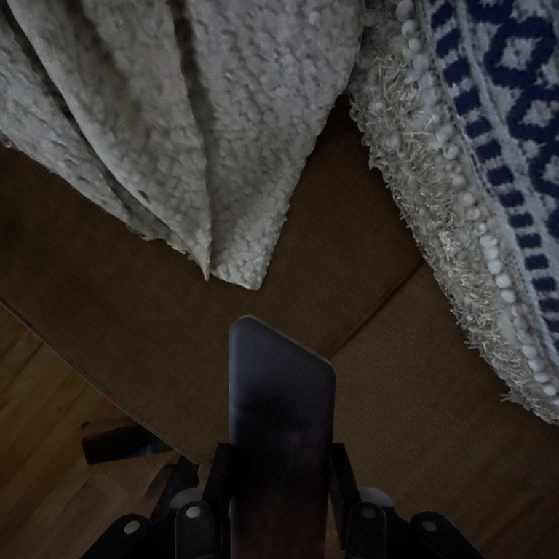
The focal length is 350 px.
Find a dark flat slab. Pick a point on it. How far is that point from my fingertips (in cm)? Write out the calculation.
Where the fingertips would meet: pixel (281, 458), depth ≈ 16.6 cm
Dark flat slab: pixel (266, 379), depth ≈ 15.9 cm
Forward = object depth − fingertip depth = 15.9 − 16.6 = -0.7 cm
Right of the fingertips ≈ -0.7 cm
Down from the fingertips ≈ -4.0 cm
Total distance = √(forward² + right² + down²) = √((-0.7)² + (-0.7)² + (-4.0)²) = 4.1 cm
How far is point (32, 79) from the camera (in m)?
0.221
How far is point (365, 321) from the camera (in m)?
0.403
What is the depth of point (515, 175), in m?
0.269
